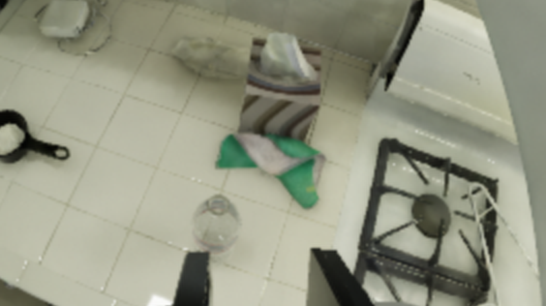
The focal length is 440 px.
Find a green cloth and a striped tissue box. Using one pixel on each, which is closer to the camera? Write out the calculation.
Green cloth: at (276, 156), depth ~ 70.5 cm
Striped tissue box: at (274, 98), depth ~ 62.9 cm
Comparison: 62.9 < 70.5
Closer: striped tissue box
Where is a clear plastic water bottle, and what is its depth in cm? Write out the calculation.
Pixel: (207, 234)
Edge pixels: (192, 230), (239, 230)
Size in pixels = 239 - 192 = 47 px
Physical size ~ 5.6 cm
Depth = focal length * physical size / size in pixels = 440 * 5.6 / 47 = 52.4 cm
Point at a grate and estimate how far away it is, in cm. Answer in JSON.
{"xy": [383, 149], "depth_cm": 76.0}
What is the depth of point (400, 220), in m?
0.725
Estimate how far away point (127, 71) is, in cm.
78.9
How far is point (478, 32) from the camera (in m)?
0.560
